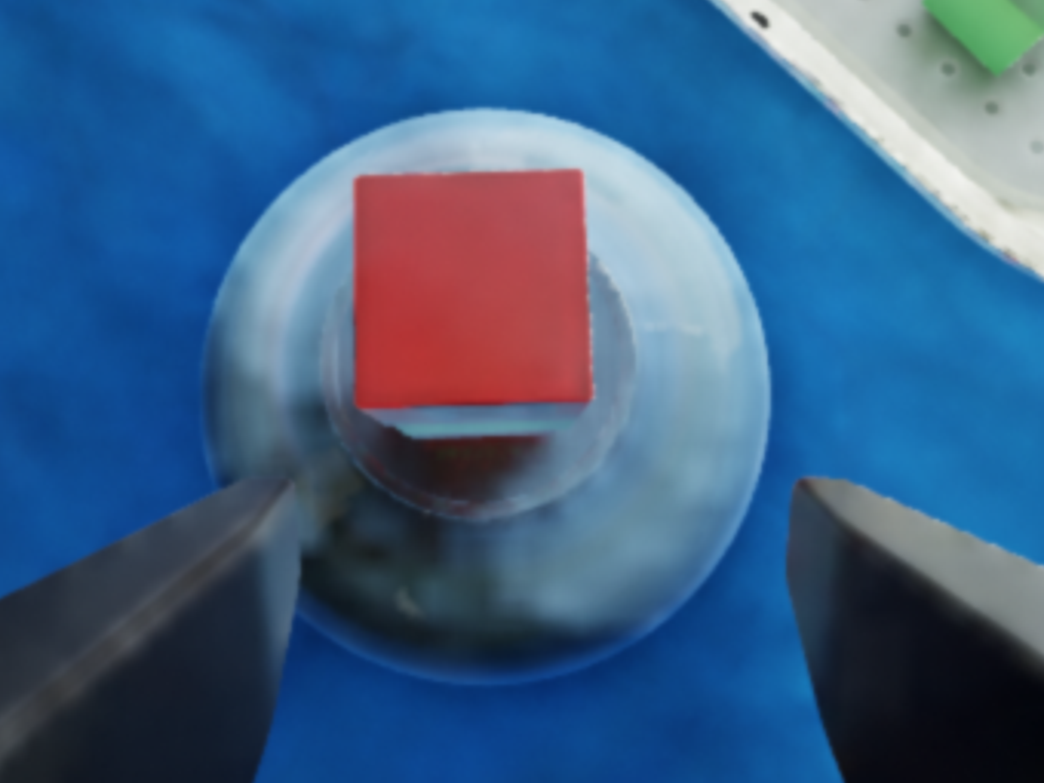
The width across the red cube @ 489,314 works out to 0.029 meters.
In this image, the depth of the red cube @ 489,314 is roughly 0.141 meters.
